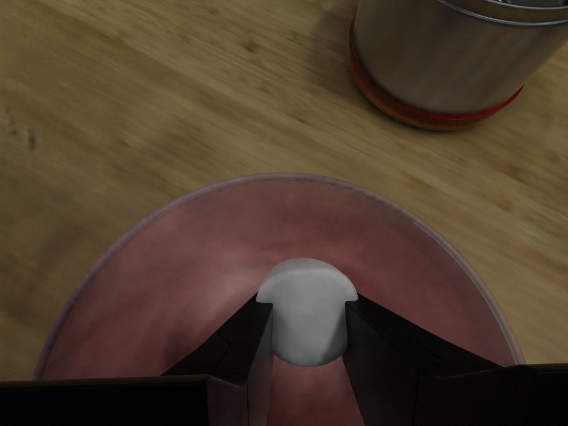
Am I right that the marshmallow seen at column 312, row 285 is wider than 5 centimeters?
no

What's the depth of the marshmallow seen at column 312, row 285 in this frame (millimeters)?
94

